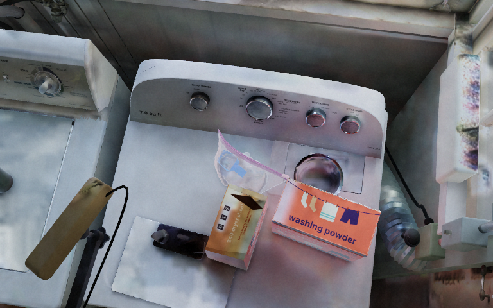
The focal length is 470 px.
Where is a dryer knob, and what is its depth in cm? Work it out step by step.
Location: (196, 102)
Edges: (190, 98), (209, 103)
Size in pixels = √((209 − 190)² + (103 − 98)²) = 20 px
True size ≈ 4.9 cm
Depth = focal length × true size ÷ size in pixels = 470 × 4.9 ÷ 20 = 115.2 cm
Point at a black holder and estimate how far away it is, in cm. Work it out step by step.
Location: (196, 246)
Edges: (175, 252), (182, 229)
Size in pixels = √((182 − 175)² + (252 − 229)²) = 24 px
True size ≈ 6.2 cm
Depth = focal length × true size ÷ size in pixels = 470 × 6.2 ÷ 24 = 121.4 cm
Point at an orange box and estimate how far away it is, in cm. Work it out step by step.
Location: (311, 212)
Edges: (278, 204), (372, 238)
Size in pixels = √((372 − 278)² + (238 − 204)²) = 100 px
True size ≈ 21.4 cm
Depth = focal length × true size ÷ size in pixels = 470 × 21.4 ÷ 100 = 100.6 cm
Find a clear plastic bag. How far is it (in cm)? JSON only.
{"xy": [230, 171], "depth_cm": 123.1}
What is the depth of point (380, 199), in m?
1.354
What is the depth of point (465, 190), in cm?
107.8
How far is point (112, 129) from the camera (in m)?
1.418
